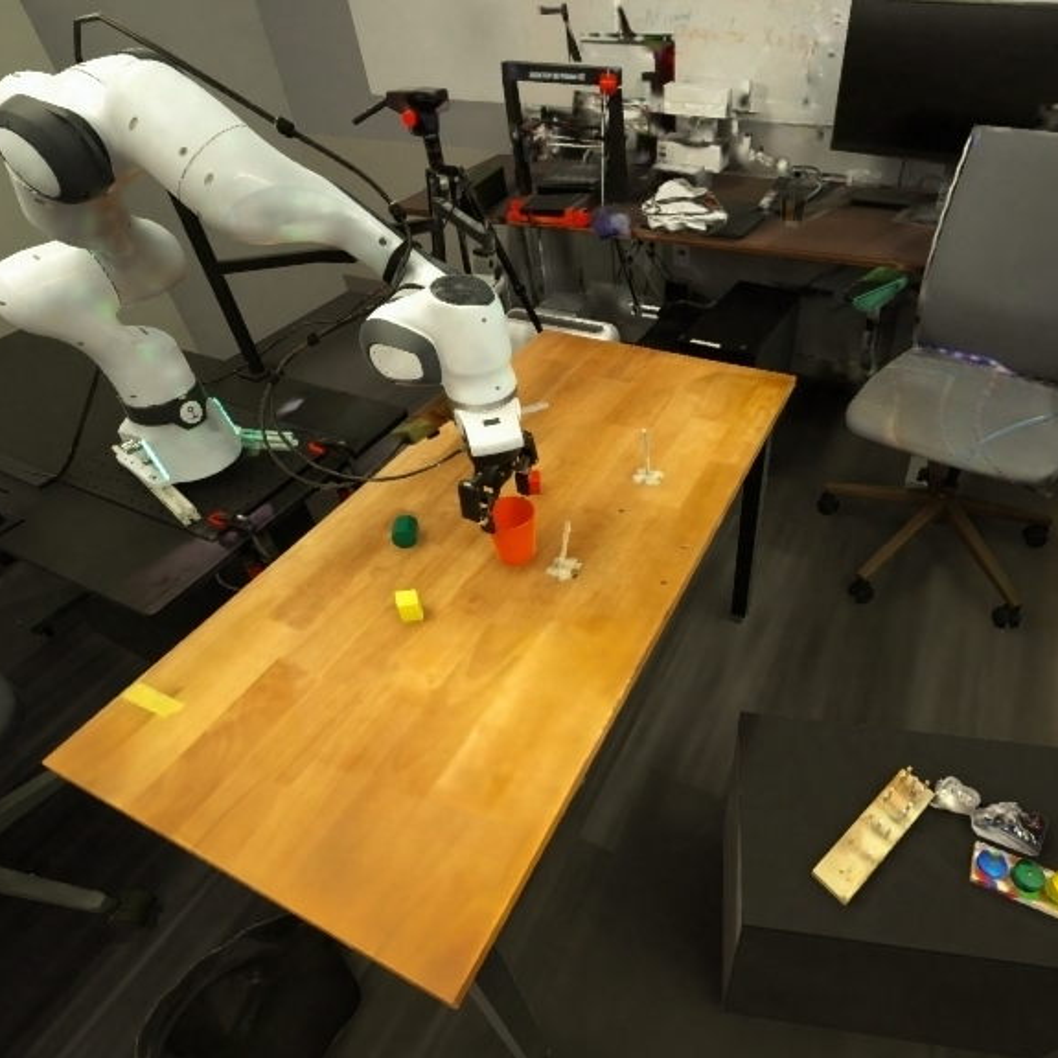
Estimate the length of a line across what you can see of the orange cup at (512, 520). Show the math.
Real size ≈ 10.6 cm
Endpoints: (512, 495), (512, 566)
Apparent size = 566 − 495 = 71 px
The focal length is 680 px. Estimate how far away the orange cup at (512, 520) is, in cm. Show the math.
Depth = focal length × real size / apparent size = 680 × 10.6 / 71 = 101.5 cm
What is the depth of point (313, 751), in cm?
81.0
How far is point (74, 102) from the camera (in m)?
0.696
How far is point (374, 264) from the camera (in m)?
0.855
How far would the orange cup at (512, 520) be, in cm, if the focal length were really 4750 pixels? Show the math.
Depth = focal length × real size / apparent size = 4750 × 10.6 / 71 = 709.2 cm
